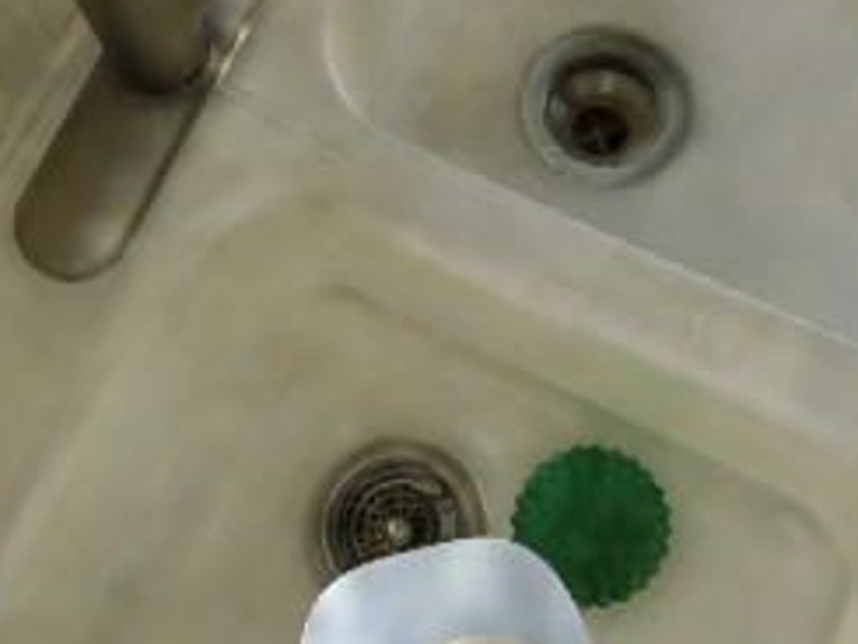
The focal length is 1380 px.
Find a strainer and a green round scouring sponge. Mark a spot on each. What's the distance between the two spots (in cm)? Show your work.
Strainer: pixel (390, 530), depth ≈ 89.1 cm
Green round scouring sponge: pixel (621, 519), depth ≈ 82.8 cm
Difference across the image ≈ 14.3 cm
Depth difference = 89.1 − 82.8 = 6.3 cm
Straight-line distance = √(difference across the image² + depth difference²) = √(14.3² + 6.3²) = 15.6 cm
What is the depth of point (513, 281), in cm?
74.4
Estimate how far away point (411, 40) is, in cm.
93.8
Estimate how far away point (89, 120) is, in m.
0.72
